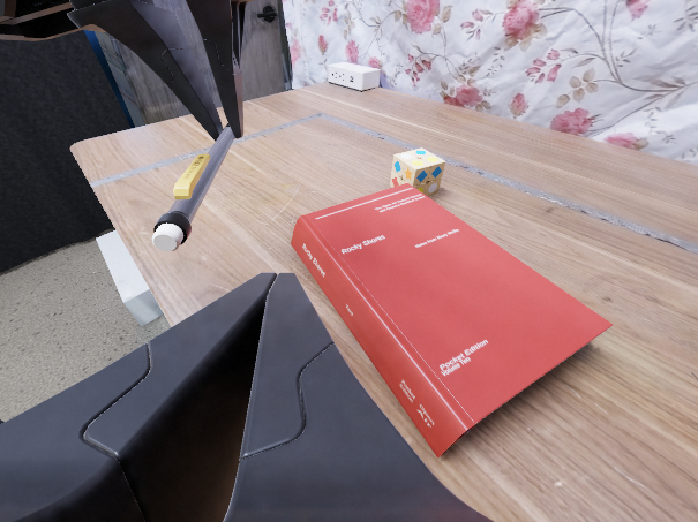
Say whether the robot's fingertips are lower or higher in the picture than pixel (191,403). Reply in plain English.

In the picture, the robot's fingertips appear higher than pixel (191,403).

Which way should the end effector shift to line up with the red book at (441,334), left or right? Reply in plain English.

With respect to the fingers, the red book is located on the right.

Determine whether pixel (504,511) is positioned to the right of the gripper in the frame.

yes

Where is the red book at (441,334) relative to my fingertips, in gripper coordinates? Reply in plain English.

The TCP reaches the red book at (441,334) after a tool-frame translation of 94 mm right, 104 mm down and 107 mm forward.

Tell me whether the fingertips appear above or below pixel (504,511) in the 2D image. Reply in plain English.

In the 2D image, the fingertips are above pixel (504,511).

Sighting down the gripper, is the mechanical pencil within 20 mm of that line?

no

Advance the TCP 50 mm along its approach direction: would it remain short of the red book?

yes

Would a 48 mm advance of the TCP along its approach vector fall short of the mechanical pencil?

no

